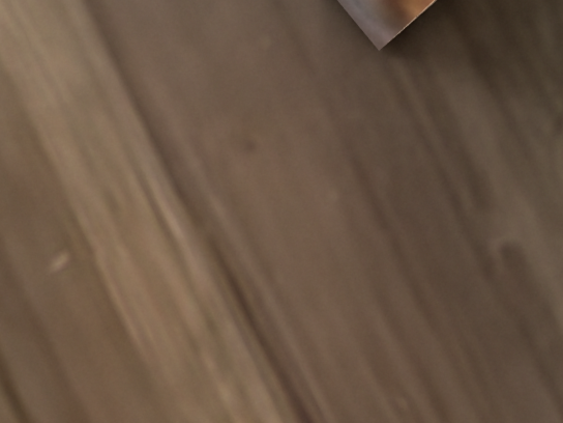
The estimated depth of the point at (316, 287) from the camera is 225 mm.
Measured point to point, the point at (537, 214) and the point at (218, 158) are 64 mm apart.
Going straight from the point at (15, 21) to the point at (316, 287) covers 80 mm.
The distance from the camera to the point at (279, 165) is 224 mm.
